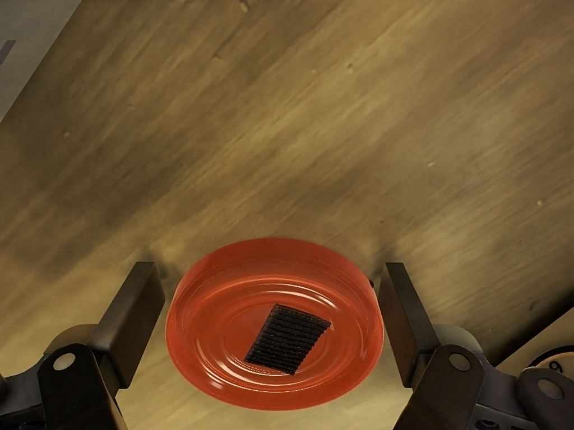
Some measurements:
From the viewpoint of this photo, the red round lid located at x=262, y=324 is 0.131 metres away.
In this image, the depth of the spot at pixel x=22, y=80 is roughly 0.091 metres.
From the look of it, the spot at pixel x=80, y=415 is 0.069 metres from the camera.
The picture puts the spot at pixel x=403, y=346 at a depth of 0.098 metres.
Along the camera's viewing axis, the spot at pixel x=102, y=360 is 0.087 metres out.
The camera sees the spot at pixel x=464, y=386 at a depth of 0.074 metres.
